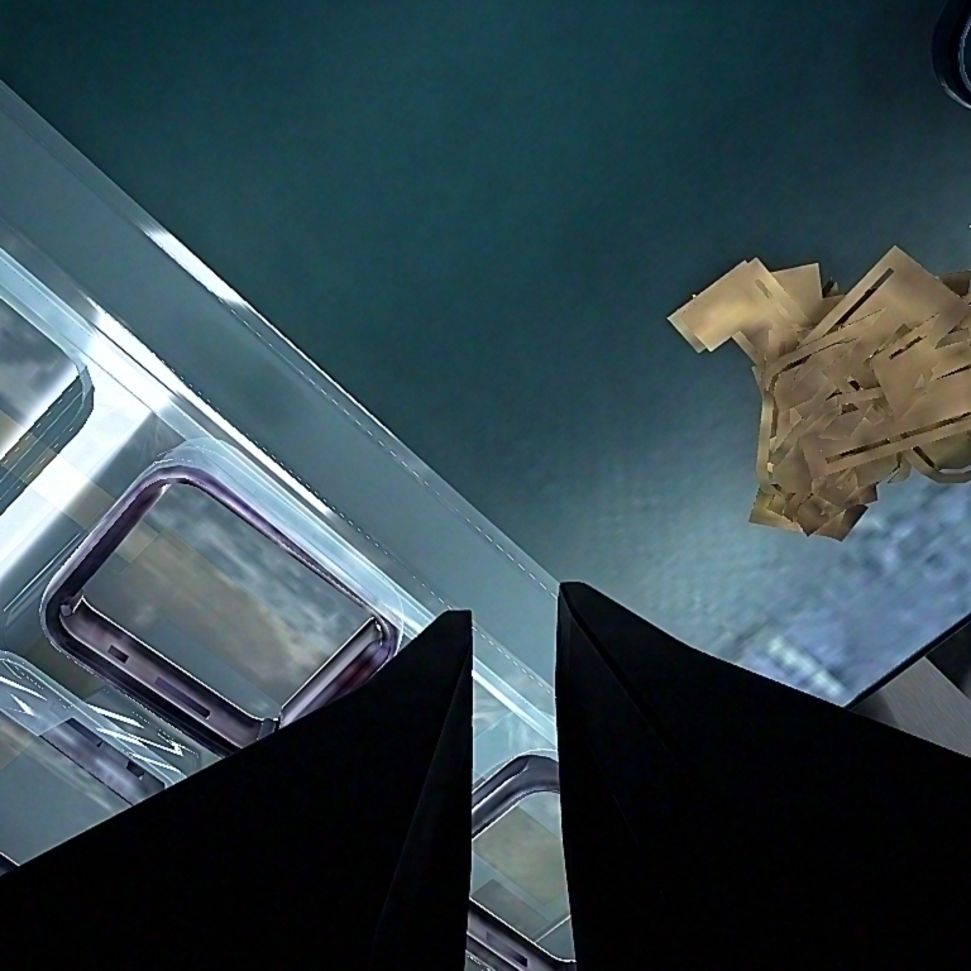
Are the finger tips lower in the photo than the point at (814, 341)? yes
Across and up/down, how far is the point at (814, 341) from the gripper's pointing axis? right by 4.5 cm and up by 1.6 cm
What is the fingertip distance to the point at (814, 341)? 7.4 cm
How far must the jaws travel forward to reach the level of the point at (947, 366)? 5.5 cm
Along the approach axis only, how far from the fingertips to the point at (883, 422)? 5.7 cm
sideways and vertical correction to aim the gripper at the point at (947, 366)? right by 6.4 cm and up by 1.3 cm
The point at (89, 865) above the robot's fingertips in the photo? no
